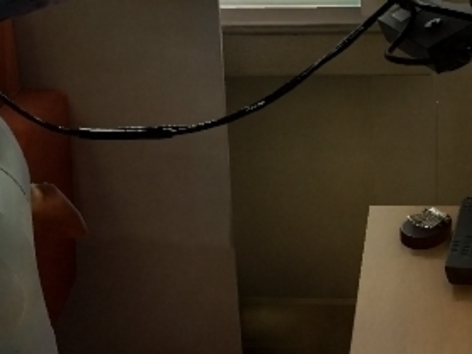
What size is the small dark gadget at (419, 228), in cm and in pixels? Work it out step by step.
True size ≈ 6.3 cm
Edge pixels: (399, 228), (451, 228)
Size in pixels = 451 − 399 = 52 px
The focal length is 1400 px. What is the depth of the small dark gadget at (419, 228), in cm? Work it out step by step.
Depth = focal length × true size / size in pixels = 1400 × 6.3 / 52 = 169.6 cm
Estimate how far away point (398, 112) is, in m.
2.451
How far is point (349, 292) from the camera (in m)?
2.686
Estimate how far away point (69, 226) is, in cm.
180.6
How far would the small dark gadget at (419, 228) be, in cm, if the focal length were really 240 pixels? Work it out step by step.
Depth = focal length × true size / size in pixels = 240 × 6.3 / 52 = 29.1 cm
